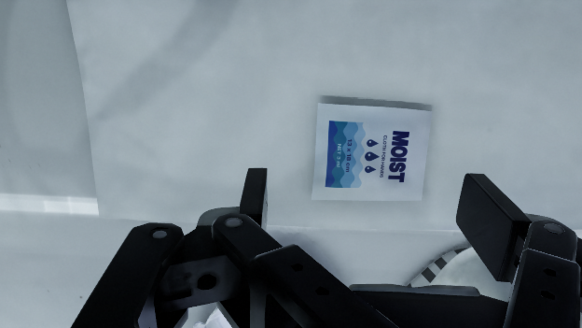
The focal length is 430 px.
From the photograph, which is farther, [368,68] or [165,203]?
[165,203]

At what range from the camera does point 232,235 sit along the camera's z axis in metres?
0.11

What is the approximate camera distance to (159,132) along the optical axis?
224mm

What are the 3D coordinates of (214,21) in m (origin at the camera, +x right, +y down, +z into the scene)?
(-0.035, -0.066, 0.201)

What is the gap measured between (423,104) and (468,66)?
0.088 feet

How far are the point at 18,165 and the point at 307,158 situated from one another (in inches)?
6.07

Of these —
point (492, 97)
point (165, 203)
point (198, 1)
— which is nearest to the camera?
point (198, 1)

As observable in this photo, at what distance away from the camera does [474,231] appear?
0.500 feet

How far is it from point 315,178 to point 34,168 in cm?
15.0

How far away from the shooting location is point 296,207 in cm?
24.1

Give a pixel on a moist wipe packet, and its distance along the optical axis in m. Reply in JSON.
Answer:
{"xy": [343, 163], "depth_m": 0.224}

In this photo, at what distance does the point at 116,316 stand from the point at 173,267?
2.6 centimetres

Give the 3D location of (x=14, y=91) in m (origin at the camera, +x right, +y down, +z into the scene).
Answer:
(-0.138, -0.036, 0.216)

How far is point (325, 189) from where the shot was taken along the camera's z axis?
0.757 feet

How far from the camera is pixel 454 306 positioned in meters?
0.09

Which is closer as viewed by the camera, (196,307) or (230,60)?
(230,60)

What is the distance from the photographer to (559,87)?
0.707 feet

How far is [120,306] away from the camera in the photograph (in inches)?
3.39
